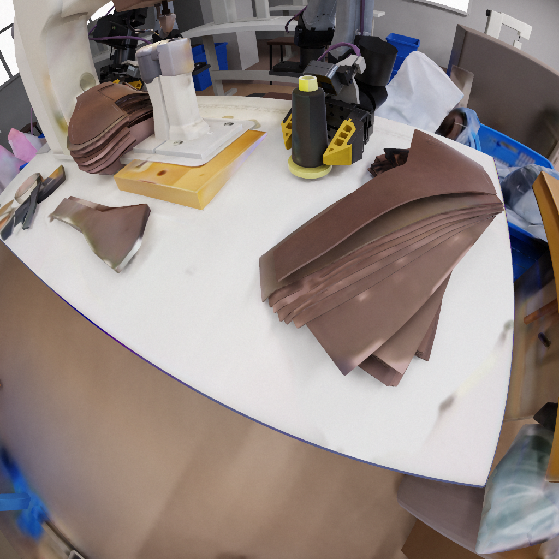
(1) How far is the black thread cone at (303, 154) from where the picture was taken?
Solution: I'd say 317 millimetres.
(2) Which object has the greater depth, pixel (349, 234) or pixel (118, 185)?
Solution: Pixel (118, 185), I'd say.
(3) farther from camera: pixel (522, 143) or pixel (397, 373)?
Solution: Pixel (522, 143), it's more distant.
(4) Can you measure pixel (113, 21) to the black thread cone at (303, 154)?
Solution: Roughly 575 millimetres.
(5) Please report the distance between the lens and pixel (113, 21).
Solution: Depth: 333 millimetres.
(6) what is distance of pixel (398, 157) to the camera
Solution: Pixel (398, 157) sits about 299 millimetres away.
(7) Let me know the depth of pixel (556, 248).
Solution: It's 286 millimetres away.
